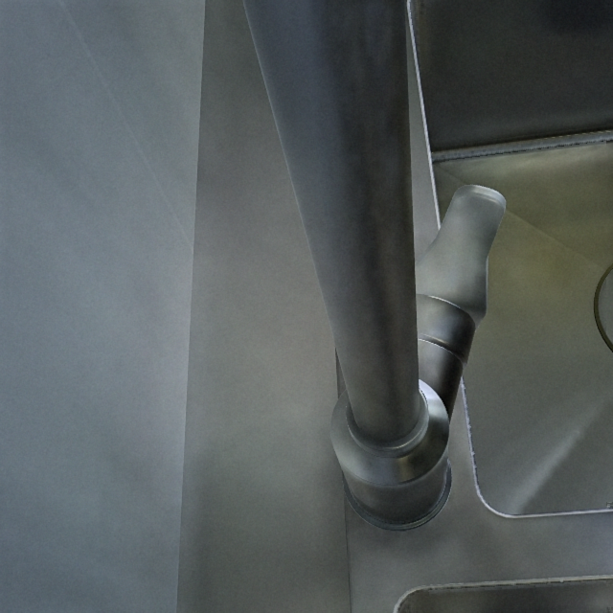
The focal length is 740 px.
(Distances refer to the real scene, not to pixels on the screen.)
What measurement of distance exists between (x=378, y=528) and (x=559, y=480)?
8.33 inches

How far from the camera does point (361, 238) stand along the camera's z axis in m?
0.14

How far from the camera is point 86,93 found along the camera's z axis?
281 millimetres

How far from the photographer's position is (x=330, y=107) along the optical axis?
111 millimetres

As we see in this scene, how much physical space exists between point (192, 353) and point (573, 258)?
0.32 metres

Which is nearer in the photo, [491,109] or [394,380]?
[394,380]

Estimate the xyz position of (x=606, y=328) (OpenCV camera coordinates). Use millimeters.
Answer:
(216, 16, 532)

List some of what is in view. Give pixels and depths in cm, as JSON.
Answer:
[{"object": "steel tap pipe", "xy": [322, 51], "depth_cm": 10.1}]

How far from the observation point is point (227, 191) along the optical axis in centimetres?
42.9

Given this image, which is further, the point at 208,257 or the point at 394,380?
the point at 208,257

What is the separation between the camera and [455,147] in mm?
614

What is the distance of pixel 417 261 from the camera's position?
29.1 cm

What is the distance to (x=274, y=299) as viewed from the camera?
15.36 inches

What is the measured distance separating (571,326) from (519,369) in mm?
52

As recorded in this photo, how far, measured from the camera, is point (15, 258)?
215 mm

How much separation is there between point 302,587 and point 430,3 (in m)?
0.38

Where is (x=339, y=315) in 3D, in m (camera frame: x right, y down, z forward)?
(0.008, 0.002, 0.175)

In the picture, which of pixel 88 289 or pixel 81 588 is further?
pixel 88 289
